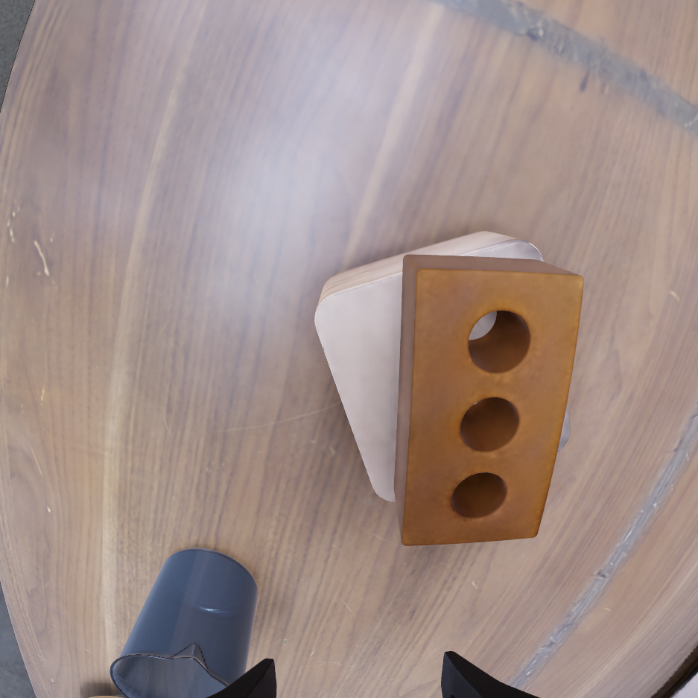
[request] What's the grasp width for the brown block near <457, 465>? Tell me briefly.
[reply] From the image, the width of the brown block near <457, 465> is estimated at 6.0cm.
